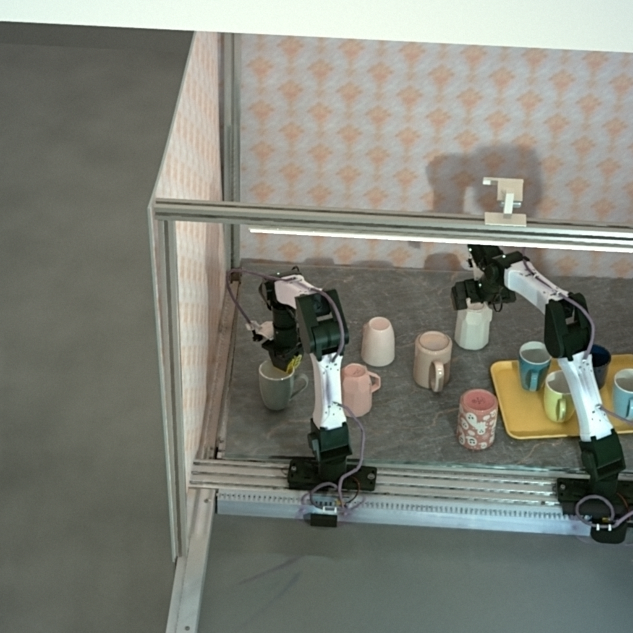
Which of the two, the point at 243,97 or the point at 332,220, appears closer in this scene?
the point at 332,220

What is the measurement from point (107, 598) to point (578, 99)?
179.8 centimetres

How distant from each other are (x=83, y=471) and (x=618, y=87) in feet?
6.253

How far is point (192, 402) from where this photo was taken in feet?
13.095

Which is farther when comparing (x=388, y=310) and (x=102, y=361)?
(x=102, y=361)

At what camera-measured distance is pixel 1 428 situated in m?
5.264

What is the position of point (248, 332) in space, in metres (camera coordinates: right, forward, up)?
(-0.168, 4.457, -0.039)

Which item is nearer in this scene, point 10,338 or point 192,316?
point 192,316

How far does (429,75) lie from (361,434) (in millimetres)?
872

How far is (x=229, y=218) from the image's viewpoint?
3293 mm

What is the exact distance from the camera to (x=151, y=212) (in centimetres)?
329.0

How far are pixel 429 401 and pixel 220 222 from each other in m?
1.146

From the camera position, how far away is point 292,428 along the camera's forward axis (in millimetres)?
4202

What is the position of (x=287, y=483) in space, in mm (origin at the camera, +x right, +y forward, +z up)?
(-65, 4068, -378)

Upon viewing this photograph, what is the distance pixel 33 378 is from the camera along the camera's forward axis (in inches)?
213.90

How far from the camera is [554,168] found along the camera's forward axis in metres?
4.443

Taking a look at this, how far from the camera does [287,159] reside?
4.477m
